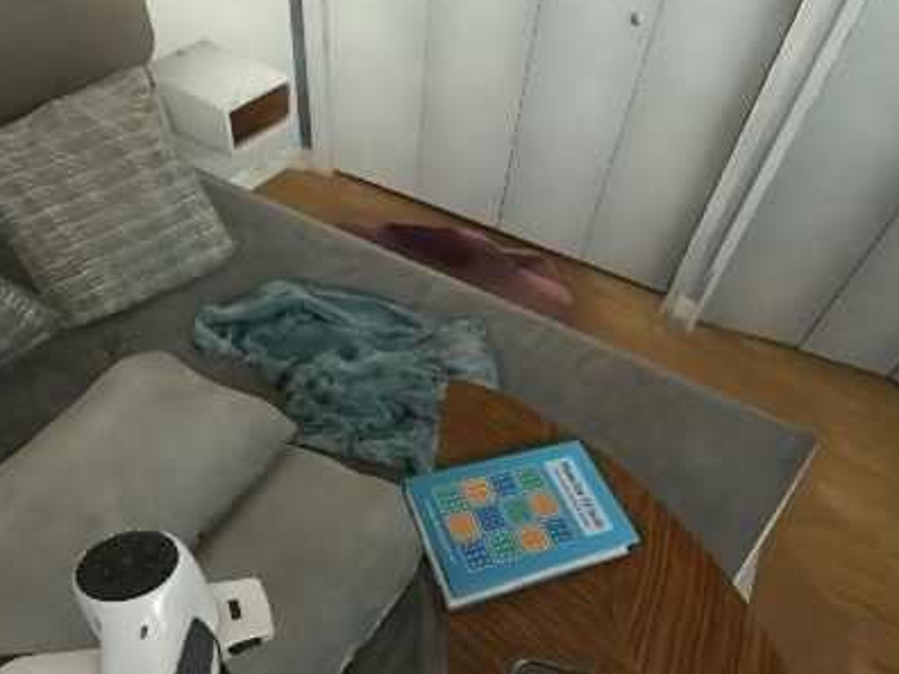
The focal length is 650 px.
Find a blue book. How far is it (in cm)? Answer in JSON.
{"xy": [532, 532], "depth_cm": 73.4}
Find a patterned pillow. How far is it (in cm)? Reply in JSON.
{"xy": [114, 205], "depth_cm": 142.1}
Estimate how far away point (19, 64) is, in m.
1.438
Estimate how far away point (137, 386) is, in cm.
110.0
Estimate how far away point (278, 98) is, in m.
2.091
